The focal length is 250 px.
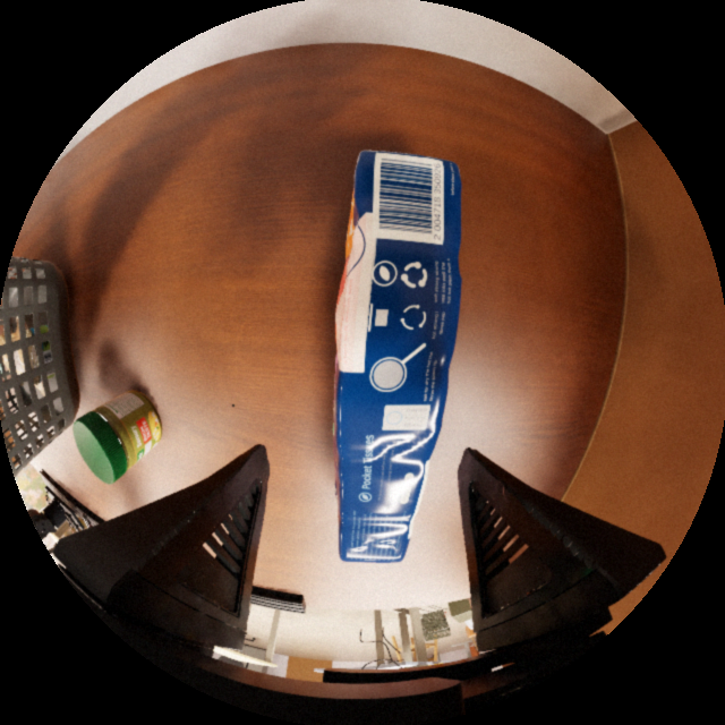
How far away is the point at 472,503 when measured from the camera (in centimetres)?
7.5

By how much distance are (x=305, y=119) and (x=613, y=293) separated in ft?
1.148

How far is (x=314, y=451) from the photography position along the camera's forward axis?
0.207 m

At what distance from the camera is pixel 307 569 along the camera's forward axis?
0.853ft

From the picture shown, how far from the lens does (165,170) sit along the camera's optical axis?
137 mm

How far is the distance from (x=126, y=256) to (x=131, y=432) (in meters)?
0.170

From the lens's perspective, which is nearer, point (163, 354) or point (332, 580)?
point (163, 354)

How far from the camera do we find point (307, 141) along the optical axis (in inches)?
5.59

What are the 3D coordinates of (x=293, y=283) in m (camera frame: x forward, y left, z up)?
(0.172, 0.050, 0.057)

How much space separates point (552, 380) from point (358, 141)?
0.270 metres

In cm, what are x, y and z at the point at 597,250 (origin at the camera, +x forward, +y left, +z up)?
(16.2, -24.4, 11.6)

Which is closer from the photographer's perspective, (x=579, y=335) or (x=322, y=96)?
(x=322, y=96)

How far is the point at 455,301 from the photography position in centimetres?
10.4

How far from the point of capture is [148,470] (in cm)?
21.8

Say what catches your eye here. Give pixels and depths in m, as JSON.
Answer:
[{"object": "jar", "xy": [141, 411], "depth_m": 0.171}, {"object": "grey plastic basket", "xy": [77, 387], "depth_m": 0.177}]

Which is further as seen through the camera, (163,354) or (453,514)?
(453,514)

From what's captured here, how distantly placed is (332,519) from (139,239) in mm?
344

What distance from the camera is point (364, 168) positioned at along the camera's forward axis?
88 mm
